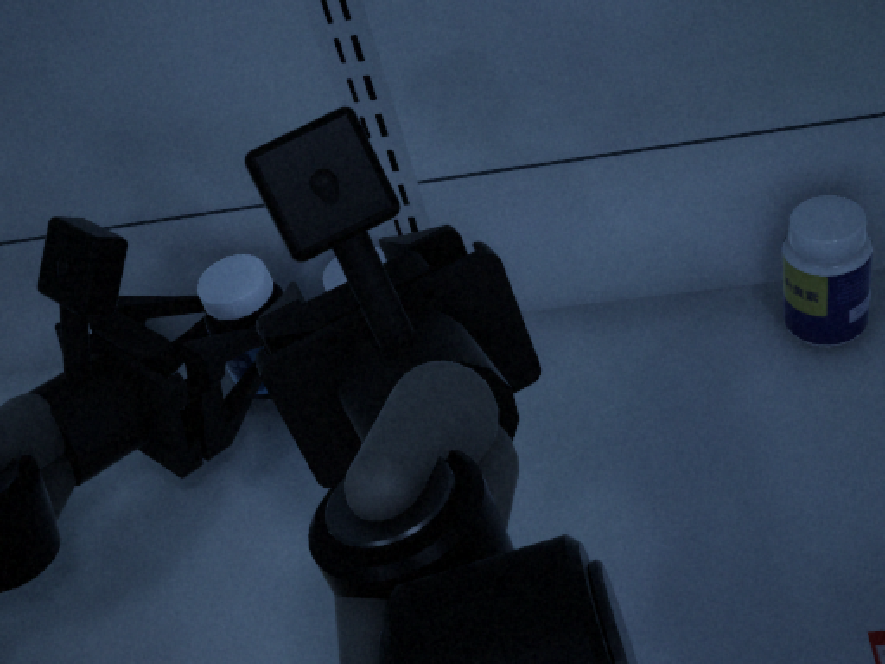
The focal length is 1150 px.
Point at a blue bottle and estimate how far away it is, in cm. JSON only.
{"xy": [814, 293], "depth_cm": 63.3}
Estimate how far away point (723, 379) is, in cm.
66.2
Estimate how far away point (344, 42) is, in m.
0.60
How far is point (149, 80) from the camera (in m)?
0.63
